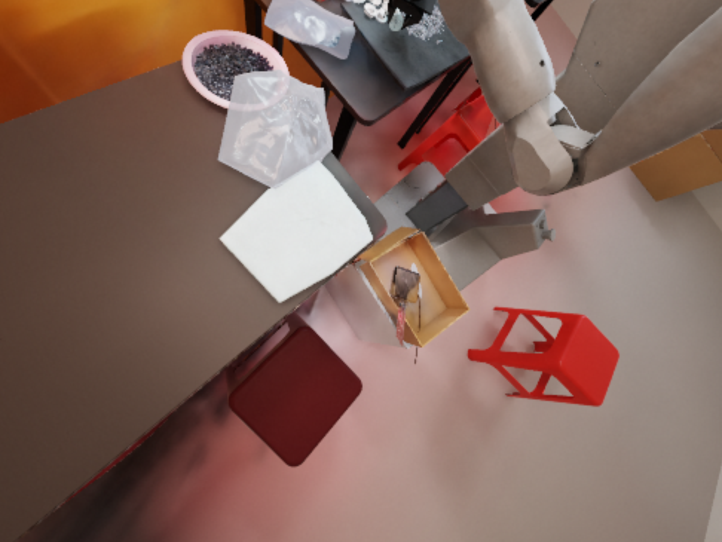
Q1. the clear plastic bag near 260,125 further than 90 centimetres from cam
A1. no

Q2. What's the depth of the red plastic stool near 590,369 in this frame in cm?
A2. Depth: 110.0 centimetres.

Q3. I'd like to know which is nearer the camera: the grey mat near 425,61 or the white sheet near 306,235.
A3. That's the white sheet.

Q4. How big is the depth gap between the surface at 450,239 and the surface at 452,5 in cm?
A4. by 54.7 centimetres

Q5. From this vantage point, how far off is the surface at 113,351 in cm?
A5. The surface at 113,351 sits about 38.2 centimetres away.

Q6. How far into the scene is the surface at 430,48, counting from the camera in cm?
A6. 71.8 centimetres or so.

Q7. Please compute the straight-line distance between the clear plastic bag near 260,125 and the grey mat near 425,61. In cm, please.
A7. Around 49.3 centimetres, point to point.

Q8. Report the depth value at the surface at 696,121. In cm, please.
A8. I'd say 35.3 centimetres.

